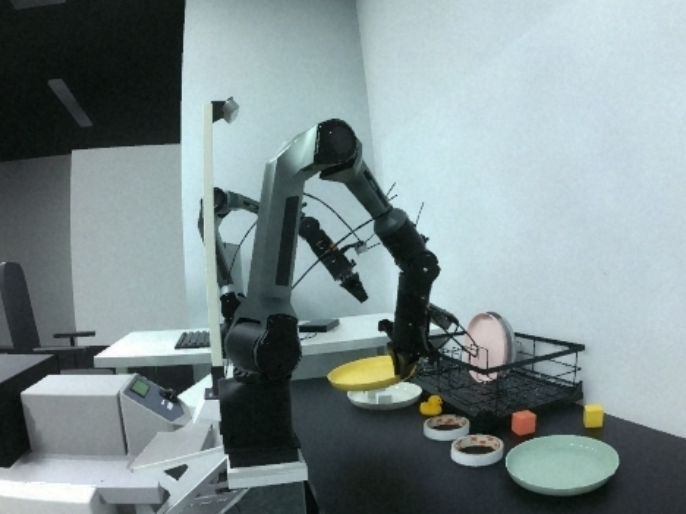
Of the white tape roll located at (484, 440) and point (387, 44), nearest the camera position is the white tape roll located at (484, 440).
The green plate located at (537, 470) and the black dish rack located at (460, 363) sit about 31 centimeters from each other.
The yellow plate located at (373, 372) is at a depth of 89 centimeters.
